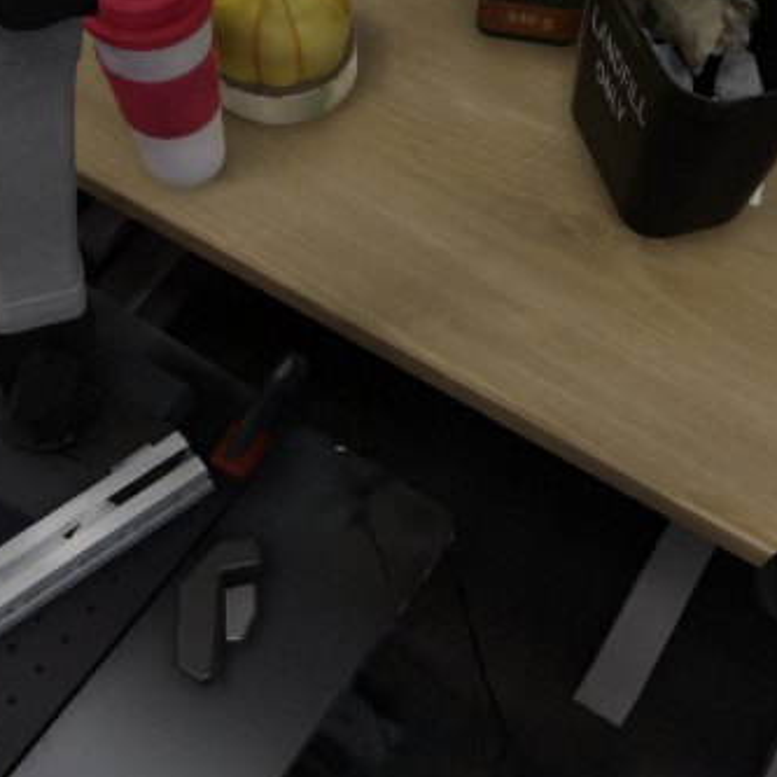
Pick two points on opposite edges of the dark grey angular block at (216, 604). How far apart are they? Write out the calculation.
Physical span: about 10.0 cm
Endpoints: (205, 685), (226, 541)
Span in the image = sqrt((226 - 205)^2 + (685 - 541)^2) = 146 px
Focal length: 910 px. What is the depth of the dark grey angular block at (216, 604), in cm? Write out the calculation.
Depth = focal length * physical span / span in the image = 910 * 10.0 / 146 = 62.3 cm
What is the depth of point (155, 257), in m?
1.586
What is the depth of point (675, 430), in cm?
66.2
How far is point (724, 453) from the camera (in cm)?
65.4
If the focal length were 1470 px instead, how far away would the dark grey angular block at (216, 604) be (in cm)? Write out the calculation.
Depth = focal length * physical span / span in the image = 1470 * 10.0 / 146 = 100.7 cm
